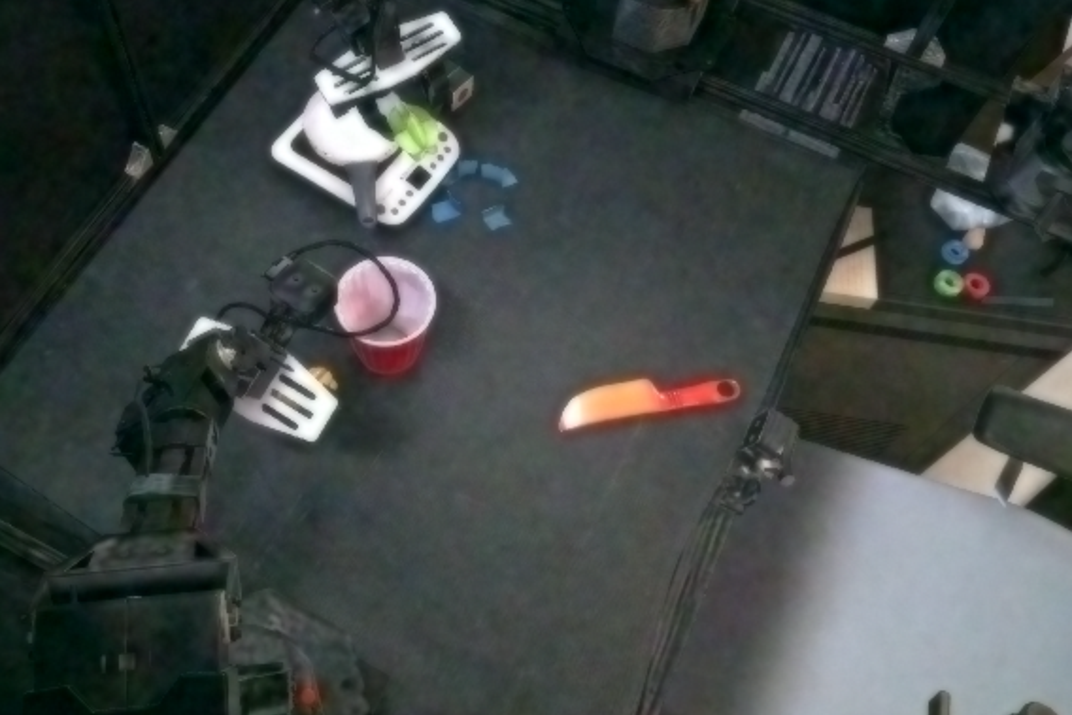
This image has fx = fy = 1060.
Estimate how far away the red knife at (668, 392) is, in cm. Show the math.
Actual size ≈ 19.0 cm
Edges: (562, 412), (735, 381)
Apparent size = √((735 − 562)² + (412 − 381)²) = 176 px
Distance = focal length × actual size / apparent size = 1060 × 19.0 / 176 = 114.4 cm
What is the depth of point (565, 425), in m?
1.098
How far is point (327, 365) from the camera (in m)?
1.125
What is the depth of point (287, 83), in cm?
131.6
